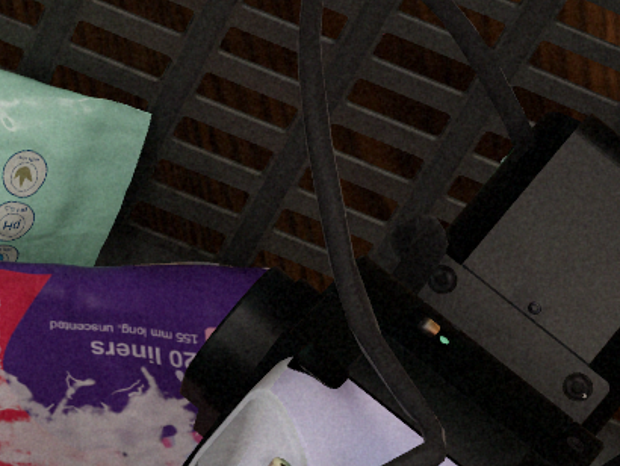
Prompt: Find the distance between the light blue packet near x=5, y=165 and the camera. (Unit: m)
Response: 1.40

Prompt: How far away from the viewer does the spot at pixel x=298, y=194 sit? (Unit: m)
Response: 1.42

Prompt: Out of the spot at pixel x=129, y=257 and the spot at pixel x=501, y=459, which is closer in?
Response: spot at pixel x=501, y=459

